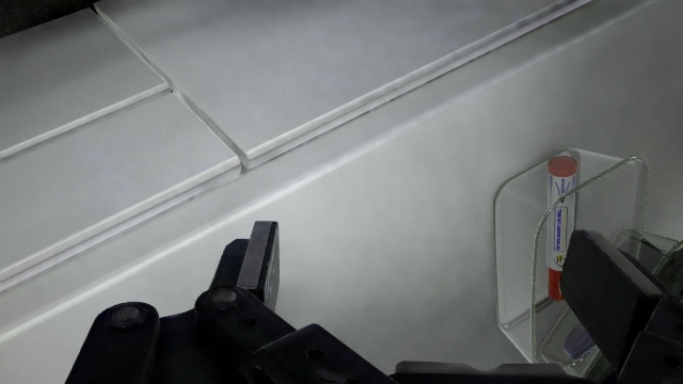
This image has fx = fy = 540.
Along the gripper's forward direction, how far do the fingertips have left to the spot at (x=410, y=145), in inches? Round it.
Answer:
around 6 in
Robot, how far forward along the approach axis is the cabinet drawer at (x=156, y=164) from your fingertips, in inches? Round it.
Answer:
around 7 in
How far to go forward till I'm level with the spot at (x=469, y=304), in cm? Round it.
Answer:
around 20 cm
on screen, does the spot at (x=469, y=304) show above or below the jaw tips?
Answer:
below
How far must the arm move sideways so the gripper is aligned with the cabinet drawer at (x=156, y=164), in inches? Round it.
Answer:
6 in left
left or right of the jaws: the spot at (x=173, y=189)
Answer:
left
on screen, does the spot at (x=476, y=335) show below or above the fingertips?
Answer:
below
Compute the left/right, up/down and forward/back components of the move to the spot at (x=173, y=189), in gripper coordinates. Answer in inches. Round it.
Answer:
5 in left, 2 in down and 6 in forward
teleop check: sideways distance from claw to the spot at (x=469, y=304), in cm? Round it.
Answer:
8 cm right
